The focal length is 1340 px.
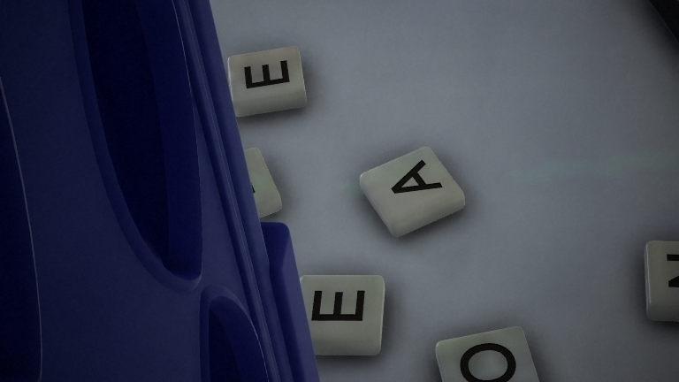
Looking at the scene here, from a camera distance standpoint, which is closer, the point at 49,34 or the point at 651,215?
the point at 49,34

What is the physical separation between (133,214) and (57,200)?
0.06 metres

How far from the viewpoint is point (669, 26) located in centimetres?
33.7

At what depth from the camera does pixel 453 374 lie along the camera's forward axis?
27.4 centimetres

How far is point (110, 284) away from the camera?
4.85 inches

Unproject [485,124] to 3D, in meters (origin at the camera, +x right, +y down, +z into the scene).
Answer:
(0.036, -0.016, 0.327)

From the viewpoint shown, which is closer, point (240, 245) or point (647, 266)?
point (240, 245)

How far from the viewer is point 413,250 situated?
30.3 centimetres

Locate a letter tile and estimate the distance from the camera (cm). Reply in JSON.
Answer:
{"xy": [405, 179], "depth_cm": 31.1}

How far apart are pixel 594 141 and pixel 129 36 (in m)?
0.19

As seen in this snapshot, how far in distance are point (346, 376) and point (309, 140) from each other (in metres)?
0.07

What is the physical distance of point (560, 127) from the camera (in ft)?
1.06

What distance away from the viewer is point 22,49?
10.2cm

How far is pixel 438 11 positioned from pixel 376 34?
0.02m

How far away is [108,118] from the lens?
0.16m

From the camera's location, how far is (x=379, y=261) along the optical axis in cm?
30.2

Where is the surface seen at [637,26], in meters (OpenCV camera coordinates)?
(0.076, -0.042, 0.345)

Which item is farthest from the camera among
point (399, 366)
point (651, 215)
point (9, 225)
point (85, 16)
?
point (651, 215)
